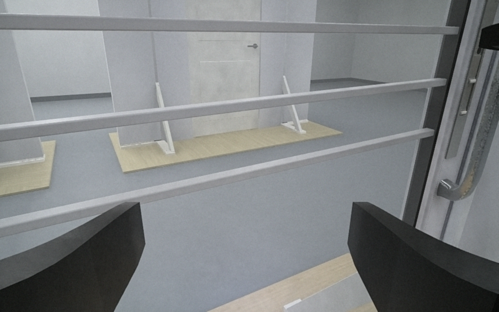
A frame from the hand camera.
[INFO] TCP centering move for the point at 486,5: 30 centimetres to the right, 11 centimetres up
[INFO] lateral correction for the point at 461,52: 27 centimetres to the right
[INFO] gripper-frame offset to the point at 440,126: 27 centimetres to the right, 4 centimetres down, 30 centimetres forward
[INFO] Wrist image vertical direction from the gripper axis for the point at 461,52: up
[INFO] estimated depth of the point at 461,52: 38 centimetres
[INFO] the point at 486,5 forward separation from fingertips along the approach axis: 31 centimetres
